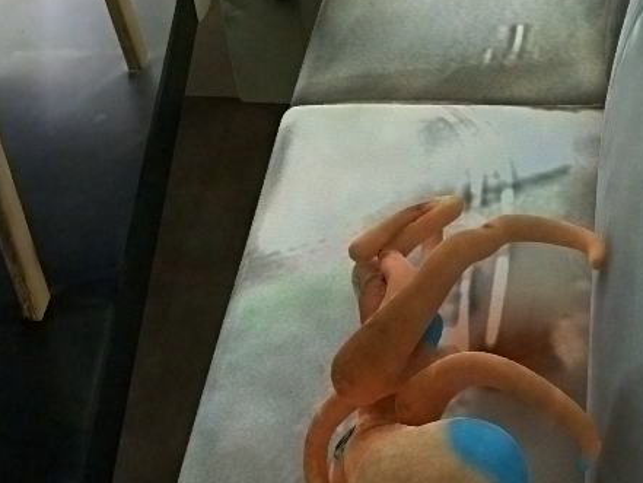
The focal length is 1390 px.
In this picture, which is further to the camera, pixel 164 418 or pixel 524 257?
pixel 164 418

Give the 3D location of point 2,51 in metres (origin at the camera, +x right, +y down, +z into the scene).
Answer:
(-0.536, -0.321, 2.405)

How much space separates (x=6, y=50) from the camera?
2.407 m

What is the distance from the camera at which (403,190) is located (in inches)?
82.13

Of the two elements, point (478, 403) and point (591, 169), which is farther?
point (591, 169)

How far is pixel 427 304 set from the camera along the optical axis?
153.8cm

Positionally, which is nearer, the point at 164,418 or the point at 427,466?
the point at 427,466

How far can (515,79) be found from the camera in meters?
2.249

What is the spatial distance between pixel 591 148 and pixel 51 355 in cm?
83.7

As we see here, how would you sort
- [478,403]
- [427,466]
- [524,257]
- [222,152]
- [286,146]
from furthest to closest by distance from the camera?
[222,152]
[286,146]
[524,257]
[478,403]
[427,466]

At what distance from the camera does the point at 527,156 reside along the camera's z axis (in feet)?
6.877

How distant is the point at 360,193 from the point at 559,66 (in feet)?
1.375

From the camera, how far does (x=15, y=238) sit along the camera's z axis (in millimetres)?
1867

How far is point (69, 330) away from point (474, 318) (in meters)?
0.551

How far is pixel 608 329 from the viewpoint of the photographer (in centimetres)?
147.0

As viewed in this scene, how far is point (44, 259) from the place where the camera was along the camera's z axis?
204.6cm

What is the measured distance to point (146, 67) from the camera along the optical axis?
91.85 inches

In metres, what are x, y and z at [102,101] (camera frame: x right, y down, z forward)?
(-0.350, -0.226, 2.283)

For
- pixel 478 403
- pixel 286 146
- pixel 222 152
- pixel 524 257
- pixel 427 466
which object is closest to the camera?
pixel 427 466

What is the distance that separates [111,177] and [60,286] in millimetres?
224

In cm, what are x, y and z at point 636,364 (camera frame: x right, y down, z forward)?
(30.3, 11.9, 132.6)

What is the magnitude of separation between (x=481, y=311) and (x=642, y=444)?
55.2 centimetres

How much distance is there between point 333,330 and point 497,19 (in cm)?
72.7
